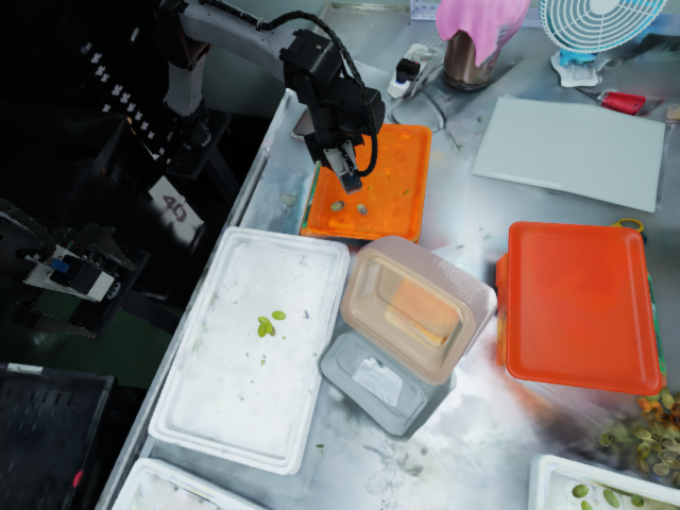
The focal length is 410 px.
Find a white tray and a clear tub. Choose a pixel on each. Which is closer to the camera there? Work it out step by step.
White tray: at (252, 376), depth ~ 84.2 cm
Clear tub: at (412, 291), depth ~ 66.0 cm
Comparison: 66.0 < 84.2
Closer: clear tub
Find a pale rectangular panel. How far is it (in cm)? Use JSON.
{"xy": [513, 137], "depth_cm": 101.7}
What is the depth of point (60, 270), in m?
0.400
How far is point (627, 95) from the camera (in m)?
1.012
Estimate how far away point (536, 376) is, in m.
0.668
